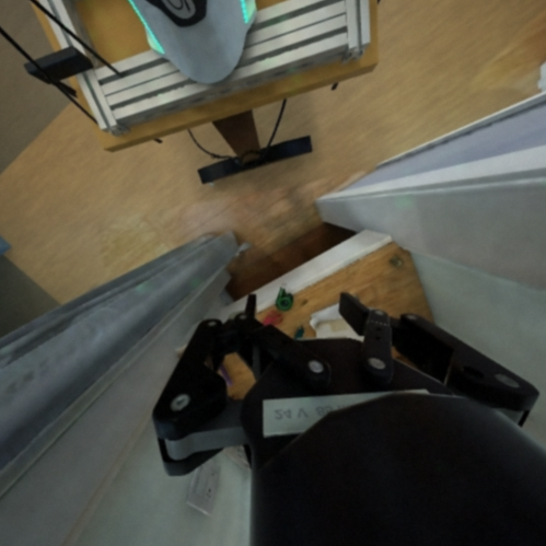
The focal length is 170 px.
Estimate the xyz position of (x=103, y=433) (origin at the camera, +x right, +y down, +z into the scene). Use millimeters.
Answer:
(-351, 331, 364)

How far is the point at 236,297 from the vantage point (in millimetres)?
1335

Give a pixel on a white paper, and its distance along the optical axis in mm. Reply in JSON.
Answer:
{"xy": [322, 314], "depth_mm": 513}

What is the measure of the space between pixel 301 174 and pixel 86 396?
117.5 cm

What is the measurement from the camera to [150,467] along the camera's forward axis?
491 mm

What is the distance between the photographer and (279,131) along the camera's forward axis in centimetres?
94.8

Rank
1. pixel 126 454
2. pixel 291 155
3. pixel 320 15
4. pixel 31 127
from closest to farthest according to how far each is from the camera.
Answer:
pixel 320 15, pixel 126 454, pixel 291 155, pixel 31 127

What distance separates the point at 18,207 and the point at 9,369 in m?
1.785

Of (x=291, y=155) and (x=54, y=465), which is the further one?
(x=291, y=155)

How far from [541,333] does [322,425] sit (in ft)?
1.473

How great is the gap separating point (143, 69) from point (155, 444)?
3.046 feet

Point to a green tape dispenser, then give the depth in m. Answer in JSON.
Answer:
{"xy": [280, 300], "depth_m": 0.486}

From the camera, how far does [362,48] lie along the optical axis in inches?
11.83

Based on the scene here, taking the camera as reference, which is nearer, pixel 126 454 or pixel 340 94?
pixel 126 454

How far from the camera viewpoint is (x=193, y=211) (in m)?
1.113

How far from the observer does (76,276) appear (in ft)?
4.250

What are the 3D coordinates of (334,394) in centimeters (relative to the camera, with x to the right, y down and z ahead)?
(2.3, 4.5, 6.4)

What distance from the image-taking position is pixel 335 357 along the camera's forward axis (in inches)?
3.22

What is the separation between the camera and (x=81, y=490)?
1.019 feet
